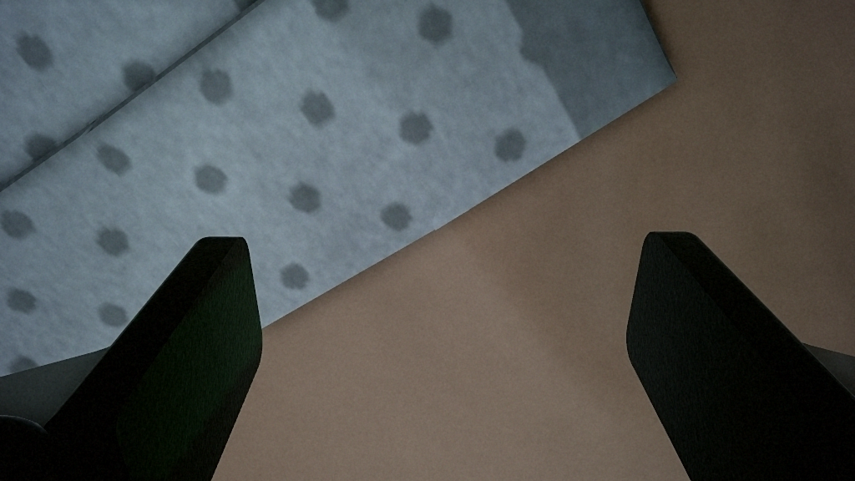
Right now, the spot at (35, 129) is 12.7 cm from the gripper tips.
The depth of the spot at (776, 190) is 17.1 cm.
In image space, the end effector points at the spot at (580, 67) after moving up.
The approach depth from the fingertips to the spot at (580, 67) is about 6.8 cm.
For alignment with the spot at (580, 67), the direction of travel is right.
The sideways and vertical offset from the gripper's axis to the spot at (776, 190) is 10.4 cm to the right and 1.8 cm down.
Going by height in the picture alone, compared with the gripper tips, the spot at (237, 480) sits lower.
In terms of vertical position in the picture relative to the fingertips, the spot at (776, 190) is further up.
